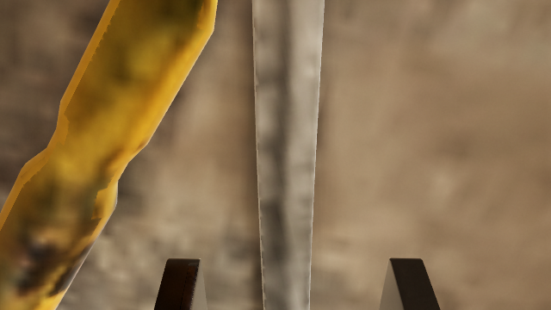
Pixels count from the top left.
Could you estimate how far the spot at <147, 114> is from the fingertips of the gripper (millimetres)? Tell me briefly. Around 49 mm, I'd say.
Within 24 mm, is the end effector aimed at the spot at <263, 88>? No
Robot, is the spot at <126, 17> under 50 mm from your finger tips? No
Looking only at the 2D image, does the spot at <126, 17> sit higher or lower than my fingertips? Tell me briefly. In the 2D image, the spot at <126, 17> appears higher than the fingertips.
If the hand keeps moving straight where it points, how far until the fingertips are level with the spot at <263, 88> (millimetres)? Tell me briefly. 18 mm ahead.
